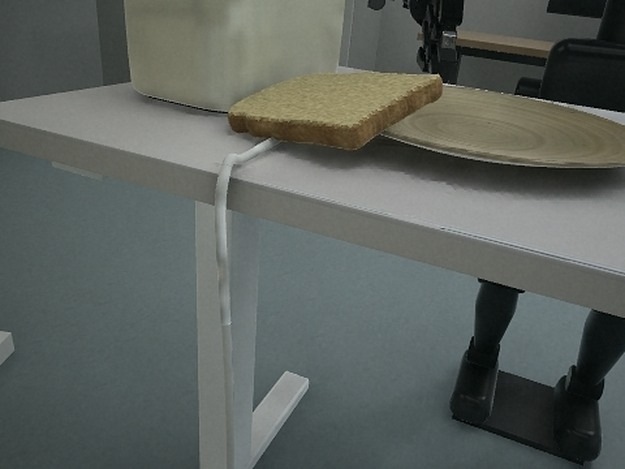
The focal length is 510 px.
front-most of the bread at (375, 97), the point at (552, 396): the bread at (375, 97)
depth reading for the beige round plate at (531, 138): 0.486 m
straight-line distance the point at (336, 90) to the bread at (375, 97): 0.044 m
